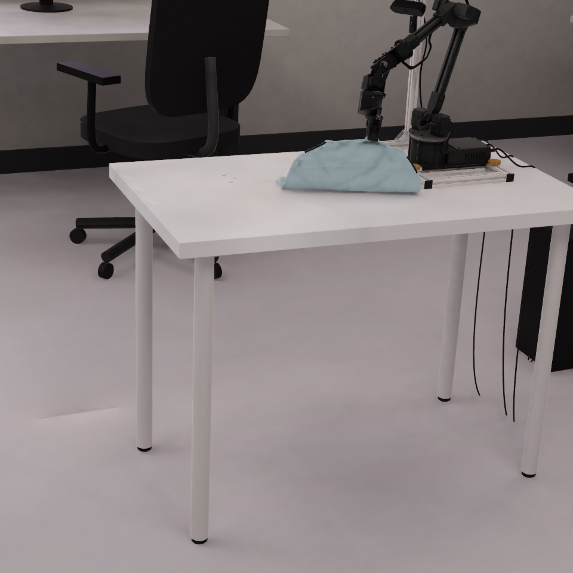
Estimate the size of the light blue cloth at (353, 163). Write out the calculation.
Real size ≈ 26.7 cm
Edge pixels: (292, 162), (413, 165)
Size in the image = sqrt((413 - 292)^2 + (165 - 162)^2) = 121 px
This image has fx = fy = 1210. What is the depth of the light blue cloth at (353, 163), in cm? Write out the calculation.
Distance = focal length * real size / size in the image = 1210 * 26.7 / 121 = 267.0 cm
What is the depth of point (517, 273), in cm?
434.9
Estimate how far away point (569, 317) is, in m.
3.543
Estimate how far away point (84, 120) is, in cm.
413.8
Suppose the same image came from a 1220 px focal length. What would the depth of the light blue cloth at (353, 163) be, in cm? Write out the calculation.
Distance = focal length * real size / size in the image = 1220 * 26.7 / 121 = 269.2 cm
